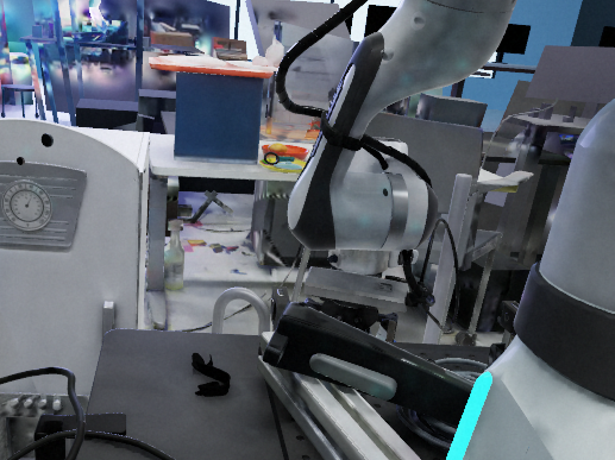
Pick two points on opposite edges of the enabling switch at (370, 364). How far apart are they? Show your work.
Real span ≈ 4.3 cm
Edges: (360, 392), (380, 338)
Apparent span = √((380 − 360)² + (392 − 338)²) = 58 px
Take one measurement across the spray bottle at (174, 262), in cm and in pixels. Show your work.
Real span ≈ 28.3 cm
Edges: (174, 218), (174, 289)
Apparent span = 289 − 218 = 71 px
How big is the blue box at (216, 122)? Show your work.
Real span ≈ 26.5 cm
Edges: (214, 162), (220, 75)
Apparent span = √((220 − 214)² + (162 − 75)²) = 87 px
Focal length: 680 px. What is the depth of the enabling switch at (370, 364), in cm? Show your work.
Distance = focal length × real span ÷ apparent span = 680 × 4.3 ÷ 58 = 50.4 cm
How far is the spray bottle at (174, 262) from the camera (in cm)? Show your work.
Distance = focal length × real span ÷ apparent span = 680 × 28.3 ÷ 71 = 271.0 cm
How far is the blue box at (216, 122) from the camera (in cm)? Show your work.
Distance = focal length × real span ÷ apparent span = 680 × 26.5 ÷ 87 = 207.1 cm
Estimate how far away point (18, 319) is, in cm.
84.5
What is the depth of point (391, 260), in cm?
95.1
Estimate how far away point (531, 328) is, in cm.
34.6
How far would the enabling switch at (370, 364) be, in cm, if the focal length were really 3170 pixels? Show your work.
Distance = focal length × real span ÷ apparent span = 3170 × 4.3 ÷ 58 = 235.0 cm
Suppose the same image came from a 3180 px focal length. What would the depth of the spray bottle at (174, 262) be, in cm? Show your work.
Distance = focal length × real span ÷ apparent span = 3180 × 28.3 ÷ 71 = 1267.5 cm
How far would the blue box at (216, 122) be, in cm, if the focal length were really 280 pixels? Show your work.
Distance = focal length × real span ÷ apparent span = 280 × 26.5 ÷ 87 = 85.3 cm
